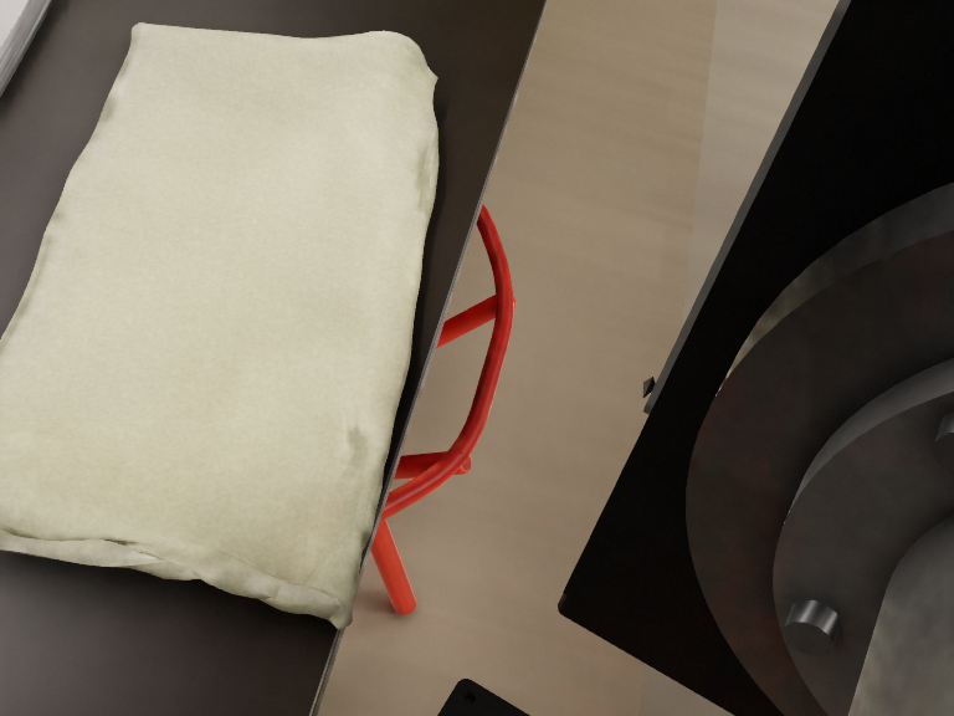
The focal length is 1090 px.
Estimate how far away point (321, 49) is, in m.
0.64
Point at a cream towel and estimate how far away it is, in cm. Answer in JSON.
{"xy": [257, 197], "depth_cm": 56.9}
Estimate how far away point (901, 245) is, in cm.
14.9
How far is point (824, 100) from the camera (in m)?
0.18
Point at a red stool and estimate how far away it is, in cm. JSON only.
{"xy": [431, 468], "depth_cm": 73.9}
